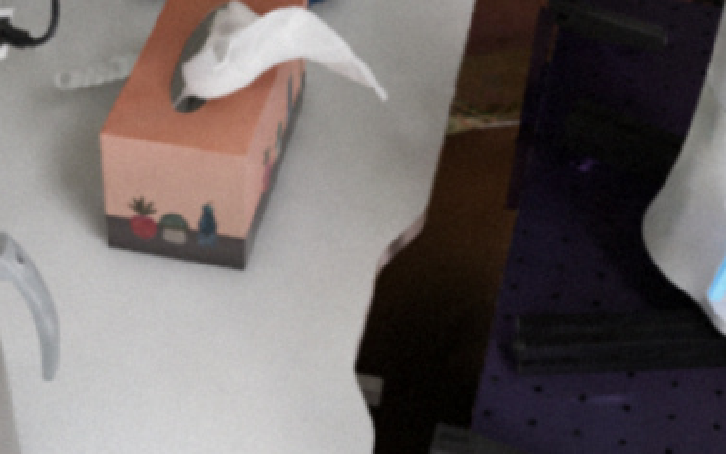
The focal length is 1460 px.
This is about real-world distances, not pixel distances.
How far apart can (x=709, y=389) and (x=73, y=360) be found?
1.525 feet

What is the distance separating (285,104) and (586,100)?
254 mm

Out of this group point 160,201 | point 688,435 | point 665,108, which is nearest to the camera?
point 688,435

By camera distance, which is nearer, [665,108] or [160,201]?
[160,201]

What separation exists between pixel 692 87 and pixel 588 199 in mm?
180

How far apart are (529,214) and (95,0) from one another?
559mm

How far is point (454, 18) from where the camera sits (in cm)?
146.4

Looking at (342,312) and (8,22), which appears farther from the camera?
(342,312)

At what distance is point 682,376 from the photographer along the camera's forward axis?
1.008 meters

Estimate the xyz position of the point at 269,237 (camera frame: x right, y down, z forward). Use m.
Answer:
(-0.078, 0.009, 1.211)

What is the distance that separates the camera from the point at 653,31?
4.159 ft

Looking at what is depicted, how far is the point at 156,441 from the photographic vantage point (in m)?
1.046

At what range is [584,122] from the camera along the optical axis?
3.794 ft

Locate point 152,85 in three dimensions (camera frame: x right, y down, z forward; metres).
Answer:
(-0.167, -0.112, 1.152)

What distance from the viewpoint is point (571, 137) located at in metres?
1.171

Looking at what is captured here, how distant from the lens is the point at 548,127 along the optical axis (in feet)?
3.920

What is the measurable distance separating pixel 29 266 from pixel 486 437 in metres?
0.316

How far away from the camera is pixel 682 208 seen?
1003 mm

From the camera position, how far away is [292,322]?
3.744 feet

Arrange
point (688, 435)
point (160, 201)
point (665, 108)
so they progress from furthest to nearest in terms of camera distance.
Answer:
point (665, 108), point (160, 201), point (688, 435)

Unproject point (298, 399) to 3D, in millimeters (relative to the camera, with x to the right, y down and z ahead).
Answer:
(-48, 128, 1084)

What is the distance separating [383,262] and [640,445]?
325 millimetres
